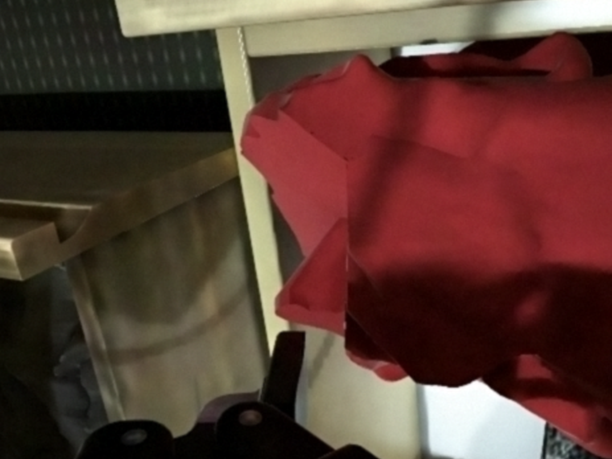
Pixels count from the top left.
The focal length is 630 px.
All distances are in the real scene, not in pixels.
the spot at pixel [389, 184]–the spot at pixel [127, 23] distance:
10.8 centimetres
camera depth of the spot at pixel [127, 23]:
20.6 centimetres
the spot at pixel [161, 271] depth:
36.3 centimetres
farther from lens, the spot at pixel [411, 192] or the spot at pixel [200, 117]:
the spot at pixel [200, 117]
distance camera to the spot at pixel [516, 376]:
15.5 centimetres
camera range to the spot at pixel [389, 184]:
15.1 centimetres
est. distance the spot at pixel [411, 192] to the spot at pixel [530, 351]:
4.7 centimetres
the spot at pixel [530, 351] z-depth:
14.6 centimetres
